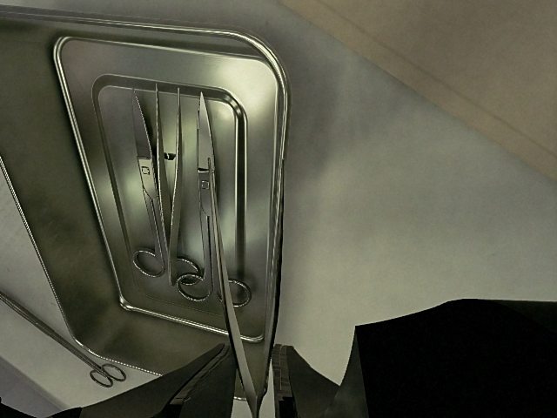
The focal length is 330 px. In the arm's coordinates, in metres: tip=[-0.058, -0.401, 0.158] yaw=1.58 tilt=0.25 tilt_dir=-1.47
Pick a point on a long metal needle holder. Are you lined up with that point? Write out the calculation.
Long metal needle holder: at (74, 351)
Spot straight below the gripper: (304, 207)
Offset right in the image ≈ -0.238 m
Offset up in the image ≈ -0.211 m
Image right, in the arm's axes = (cos(yaw), sin(yaw)) = (cos(1.58), sin(1.58)) = (-0.009, 1.000)
Image up, in the arm's axes = (-sin(yaw), cos(yaw)) = (-1.000, -0.009)
Move = offset right × image right + offset up × image up = -0.238 × (-0.009, 1.000) + (-0.211) × (-1.000, -0.009) = (0.213, -0.236) m
New position = tip + move = (-0.058, -0.401) + (0.213, -0.236) = (0.155, -0.637) m
Length of the move = √(0.213² + (-0.236)²) = 0.318 m
Lined up (within 0.02 m)? 0.318 ≥ 0.02, so no
